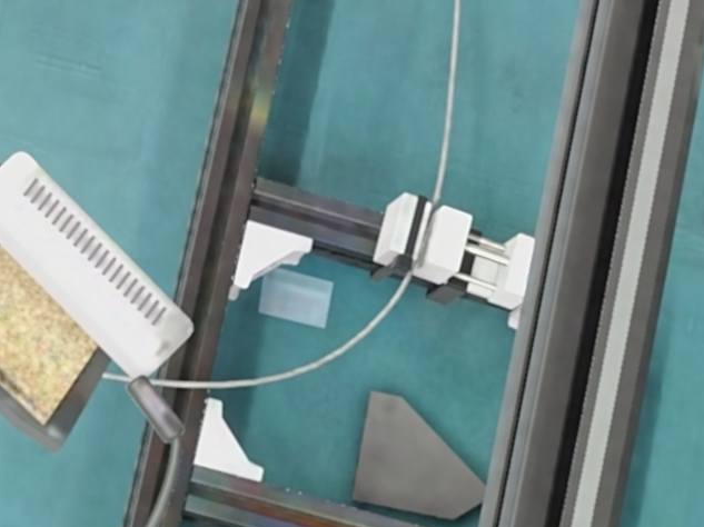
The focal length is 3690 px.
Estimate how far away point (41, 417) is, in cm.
124.7
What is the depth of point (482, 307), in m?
1.571
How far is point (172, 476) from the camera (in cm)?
124.1
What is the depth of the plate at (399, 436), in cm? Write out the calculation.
Physical span ≈ 4.6 cm
Edges: (360, 445), (466, 466)
Span in pixels = √((466 − 360)² + (466 − 445)²) = 108 px
Distance = focal length × physical span / span in pixels = 3690 × 4.6 / 108 = 157.2 cm
